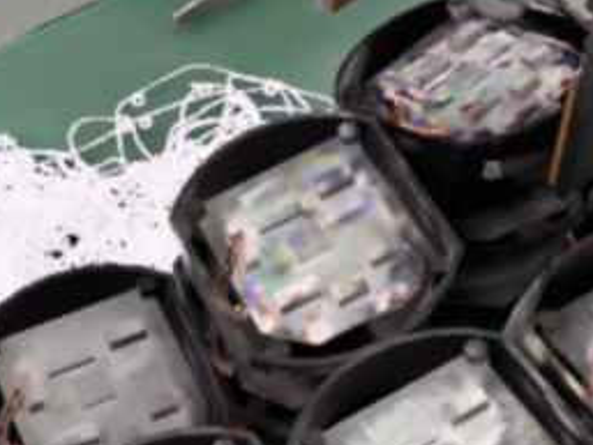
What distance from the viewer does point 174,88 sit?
0.70 m

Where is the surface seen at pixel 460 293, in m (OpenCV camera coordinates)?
(0.051, 0.022, 0.534)

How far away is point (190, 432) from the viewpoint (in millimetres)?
423

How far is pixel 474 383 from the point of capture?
1.412 feet

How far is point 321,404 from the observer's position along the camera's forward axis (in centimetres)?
43.9

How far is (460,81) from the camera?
498 millimetres

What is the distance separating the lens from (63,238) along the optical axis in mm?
652

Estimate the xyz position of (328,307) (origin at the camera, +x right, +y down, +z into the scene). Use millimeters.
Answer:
(8, 22, 455)

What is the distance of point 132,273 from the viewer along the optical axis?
50.6cm

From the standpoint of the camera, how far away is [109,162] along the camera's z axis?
666 millimetres

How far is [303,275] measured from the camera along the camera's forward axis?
0.46 m
